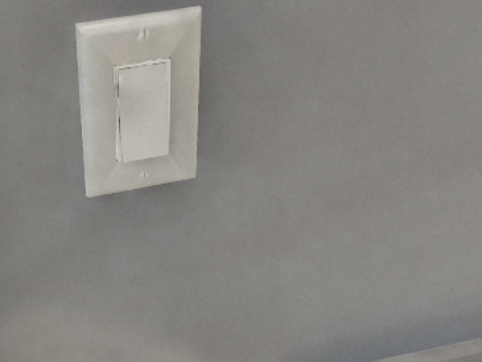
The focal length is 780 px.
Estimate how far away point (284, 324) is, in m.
0.611
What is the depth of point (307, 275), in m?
0.587
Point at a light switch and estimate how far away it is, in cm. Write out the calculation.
Location: (149, 120)
Opposite edges: (119, 112), (166, 111)
Size in pixels = √((166 − 119)² + (112 − 111)²) = 47 px
Physical size ≈ 2.9 cm
Distance from the camera = focal length × physical size / size in pixels = 780 × 2.9 / 47 = 48.1 cm
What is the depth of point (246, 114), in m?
0.488
